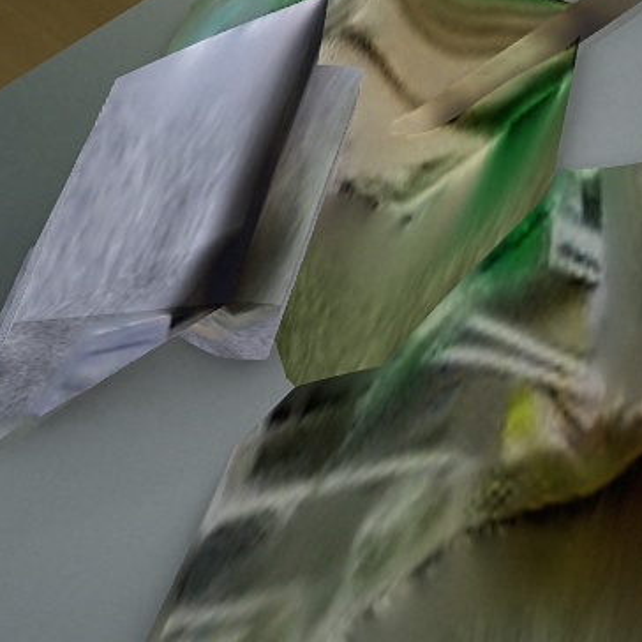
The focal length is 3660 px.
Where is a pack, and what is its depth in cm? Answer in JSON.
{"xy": [198, 217], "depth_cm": 217.7}
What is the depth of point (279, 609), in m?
2.060
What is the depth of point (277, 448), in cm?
218.2
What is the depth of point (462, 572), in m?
2.060
